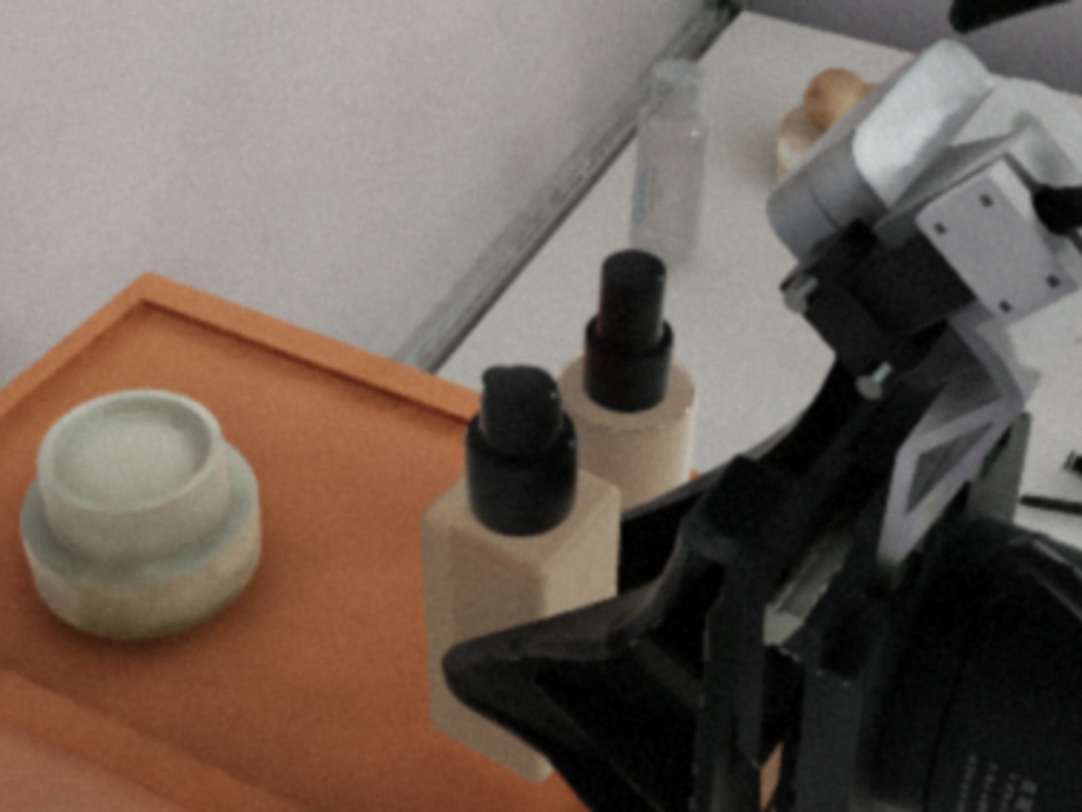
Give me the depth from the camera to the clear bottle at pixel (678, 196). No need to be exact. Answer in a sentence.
The estimated depth of the clear bottle at pixel (678, 196) from the camera is 91 centimeters.
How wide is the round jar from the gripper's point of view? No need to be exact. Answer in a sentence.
A grasp on the round jar requires a jaw opening of about 6 centimeters.
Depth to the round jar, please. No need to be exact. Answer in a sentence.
The distance between the lens and the round jar is 43 centimeters.
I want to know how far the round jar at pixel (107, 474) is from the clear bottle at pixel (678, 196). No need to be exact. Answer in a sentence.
The round jar at pixel (107, 474) and the clear bottle at pixel (678, 196) sit about 51 centimeters from each other.
